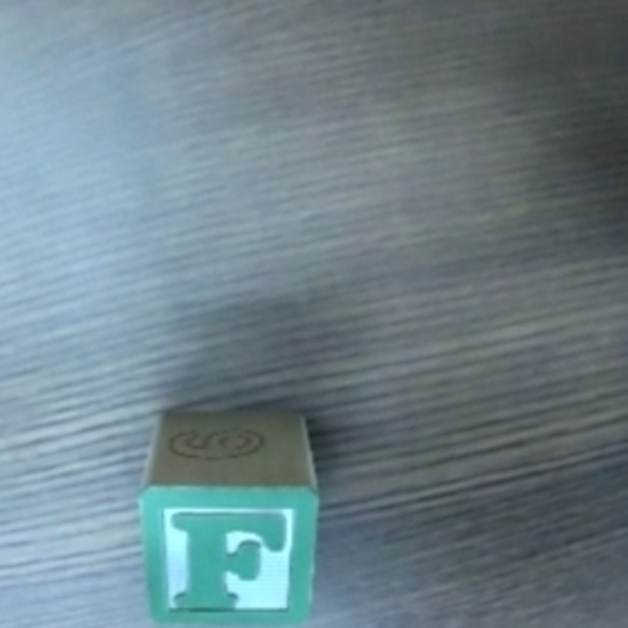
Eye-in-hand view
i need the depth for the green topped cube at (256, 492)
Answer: around 12 centimetres
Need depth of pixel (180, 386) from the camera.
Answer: around 14 centimetres
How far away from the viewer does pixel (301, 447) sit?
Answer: around 13 centimetres
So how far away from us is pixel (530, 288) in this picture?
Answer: around 14 centimetres
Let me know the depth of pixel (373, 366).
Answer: around 14 centimetres
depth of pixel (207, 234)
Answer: around 13 centimetres
